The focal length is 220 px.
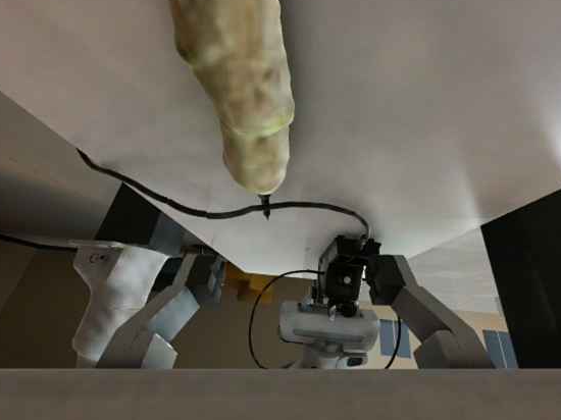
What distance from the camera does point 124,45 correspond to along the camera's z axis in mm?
111

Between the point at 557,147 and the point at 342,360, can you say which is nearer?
the point at 557,147

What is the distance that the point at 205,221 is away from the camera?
0.333 m

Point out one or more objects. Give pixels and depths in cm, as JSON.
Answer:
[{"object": "pale lumpy handle", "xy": [246, 25], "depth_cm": 6.4}, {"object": "black cord", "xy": [187, 210], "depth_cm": 17.1}]

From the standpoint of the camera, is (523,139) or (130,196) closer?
(523,139)

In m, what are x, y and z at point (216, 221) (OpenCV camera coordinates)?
(-0.091, 0.018, 0.327)

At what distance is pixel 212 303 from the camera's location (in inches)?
3.90

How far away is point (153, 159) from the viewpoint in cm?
19.8

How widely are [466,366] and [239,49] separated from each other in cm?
11.9

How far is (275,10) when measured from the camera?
0.222 feet

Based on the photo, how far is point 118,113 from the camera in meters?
0.153

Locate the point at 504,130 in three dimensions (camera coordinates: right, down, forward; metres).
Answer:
(0.133, -0.047, 0.119)

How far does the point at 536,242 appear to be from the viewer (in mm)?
194

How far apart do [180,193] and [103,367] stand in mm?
205

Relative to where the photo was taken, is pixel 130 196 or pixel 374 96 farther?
pixel 130 196

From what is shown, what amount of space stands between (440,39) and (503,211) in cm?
20.4

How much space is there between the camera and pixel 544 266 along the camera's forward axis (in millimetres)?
184
